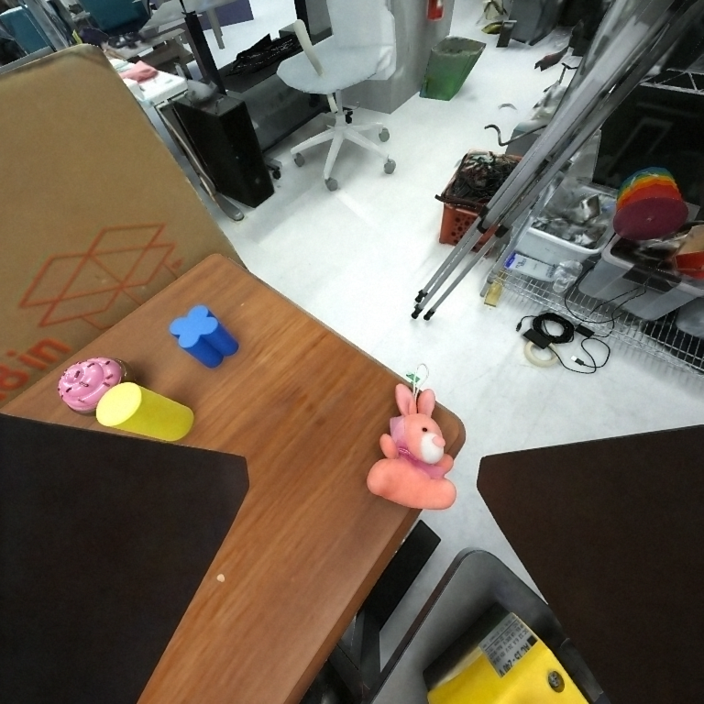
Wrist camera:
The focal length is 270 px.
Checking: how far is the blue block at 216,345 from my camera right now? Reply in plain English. In this image, the depth of the blue block at 216,345 is roughly 0.238 meters.
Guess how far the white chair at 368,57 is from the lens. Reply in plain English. The white chair at 368,57 lies at roughly 1.353 meters from the camera.
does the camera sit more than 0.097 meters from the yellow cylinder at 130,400 yes
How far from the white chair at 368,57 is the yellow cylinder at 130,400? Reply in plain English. The direct distance between the yellow cylinder at 130,400 and the white chair at 368,57 works out to 1.939 meters.
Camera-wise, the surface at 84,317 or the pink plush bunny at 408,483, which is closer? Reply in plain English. Of the two, the surface at 84,317 and the pink plush bunny at 408,483, the one nearest the camera is the pink plush bunny at 408,483.
